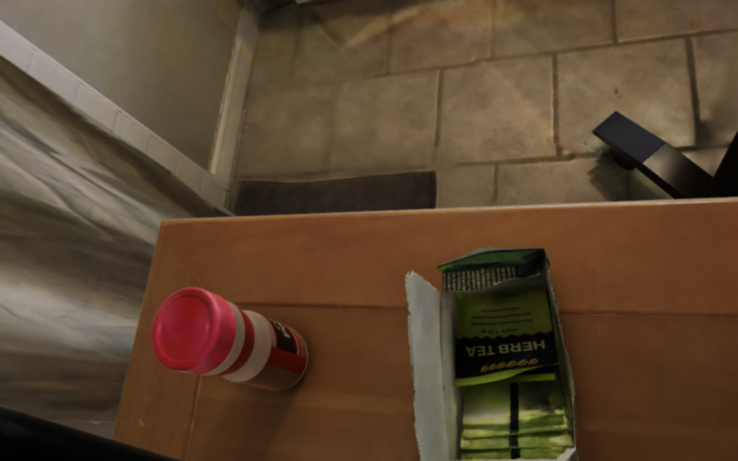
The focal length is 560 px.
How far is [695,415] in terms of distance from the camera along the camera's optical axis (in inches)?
13.96

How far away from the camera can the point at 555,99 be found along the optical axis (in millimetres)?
1428

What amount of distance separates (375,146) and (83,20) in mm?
765

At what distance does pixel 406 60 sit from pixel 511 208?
50.32 inches

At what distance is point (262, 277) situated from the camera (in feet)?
1.632

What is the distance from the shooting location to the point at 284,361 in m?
0.417

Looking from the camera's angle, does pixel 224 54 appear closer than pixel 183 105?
No

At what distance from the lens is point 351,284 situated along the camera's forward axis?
46.6 centimetres

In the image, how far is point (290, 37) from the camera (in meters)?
1.814

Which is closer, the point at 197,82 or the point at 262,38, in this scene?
the point at 197,82

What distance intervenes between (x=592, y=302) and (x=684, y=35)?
4.158 ft

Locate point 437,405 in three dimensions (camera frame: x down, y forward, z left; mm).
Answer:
(99, 315, -39)

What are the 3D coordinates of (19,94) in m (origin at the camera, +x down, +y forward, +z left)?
(-0.218, 0.892, 0.561)

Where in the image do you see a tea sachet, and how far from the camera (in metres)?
[524,325], 0.378 metres

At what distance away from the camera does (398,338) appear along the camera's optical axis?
0.437m

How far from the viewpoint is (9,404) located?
85.4cm

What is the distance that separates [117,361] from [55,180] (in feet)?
1.111

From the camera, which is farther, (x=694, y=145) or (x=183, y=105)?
(x=183, y=105)
